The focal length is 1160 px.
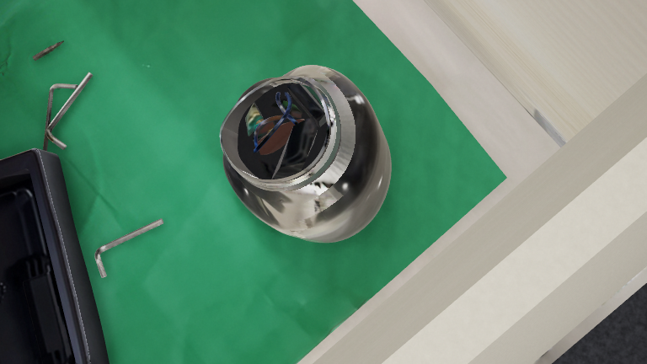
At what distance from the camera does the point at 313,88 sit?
715mm

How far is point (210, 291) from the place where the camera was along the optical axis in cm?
86.4

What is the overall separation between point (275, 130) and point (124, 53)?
0.251 metres

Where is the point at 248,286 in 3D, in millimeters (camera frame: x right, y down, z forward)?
(-56, 78, 860)

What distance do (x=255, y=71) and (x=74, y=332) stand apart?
238mm

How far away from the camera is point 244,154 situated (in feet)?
2.409

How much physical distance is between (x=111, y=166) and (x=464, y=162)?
0.272 meters

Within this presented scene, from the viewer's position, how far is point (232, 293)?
0.861m

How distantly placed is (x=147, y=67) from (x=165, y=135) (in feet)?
0.188

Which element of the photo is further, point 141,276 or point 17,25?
point 17,25

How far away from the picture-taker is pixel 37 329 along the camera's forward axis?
877 millimetres

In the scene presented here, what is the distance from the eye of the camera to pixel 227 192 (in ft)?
2.874

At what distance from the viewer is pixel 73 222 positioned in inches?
35.03

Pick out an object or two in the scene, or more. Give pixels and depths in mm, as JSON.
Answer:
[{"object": "small bent hex key", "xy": [68, 87], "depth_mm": 912}]

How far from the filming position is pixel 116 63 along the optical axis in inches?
35.87

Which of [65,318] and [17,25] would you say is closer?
[65,318]

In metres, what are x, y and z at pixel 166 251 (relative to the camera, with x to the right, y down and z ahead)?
(-0.119, 0.053, 0.876)
